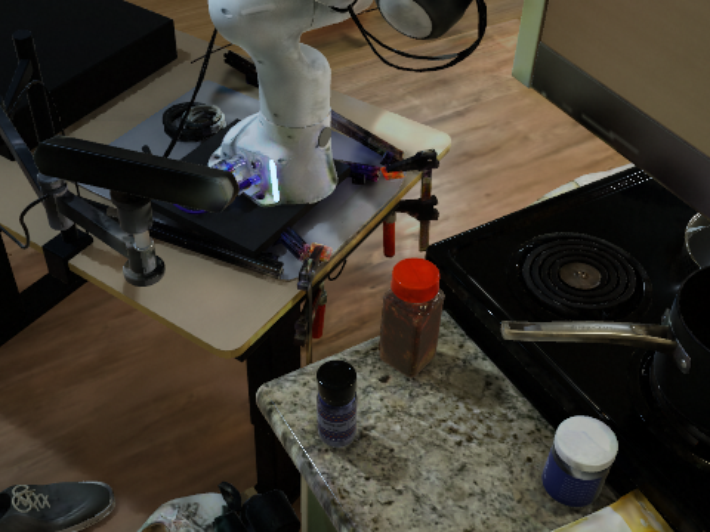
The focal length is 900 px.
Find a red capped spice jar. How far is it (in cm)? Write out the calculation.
Location: (408, 355)
Endpoints: (380, 328), (439, 334)
Size in pixels = √((439 - 380)² + (334 - 328)²) = 59 px
Actual size ≈ 7.4 cm
Distance = focal length × actual size / size in pixels = 900 × 7.4 / 59 = 112.9 cm
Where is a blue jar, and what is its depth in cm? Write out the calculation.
Location: (574, 489)
Endpoints: (544, 467), (601, 490)
Size in pixels = √((601 - 544)² + (490 - 467)²) = 61 px
Actual size ≈ 6.4 cm
Distance = focal length × actual size / size in pixels = 900 × 6.4 / 61 = 94.4 cm
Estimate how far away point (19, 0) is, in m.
1.83
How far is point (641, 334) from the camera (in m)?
0.96
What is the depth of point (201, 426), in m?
2.10
